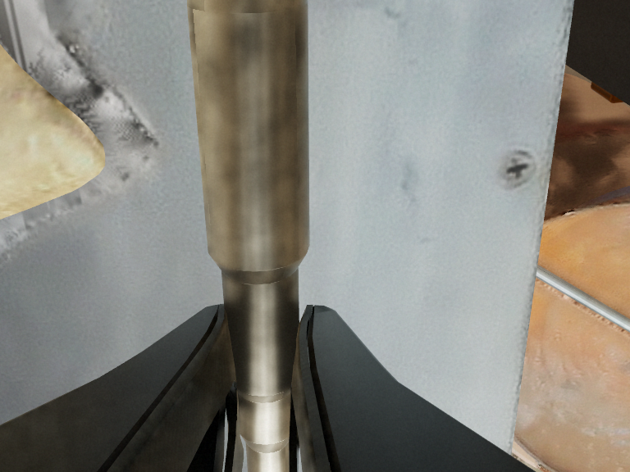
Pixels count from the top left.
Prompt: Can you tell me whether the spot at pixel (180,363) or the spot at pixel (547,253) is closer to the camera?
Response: spot at pixel (180,363)

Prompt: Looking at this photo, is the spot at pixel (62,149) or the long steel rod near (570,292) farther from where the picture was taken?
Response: long steel rod near (570,292)

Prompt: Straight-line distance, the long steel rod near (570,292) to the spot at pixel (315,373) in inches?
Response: 20.4

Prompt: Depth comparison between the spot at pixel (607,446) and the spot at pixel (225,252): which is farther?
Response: spot at pixel (607,446)

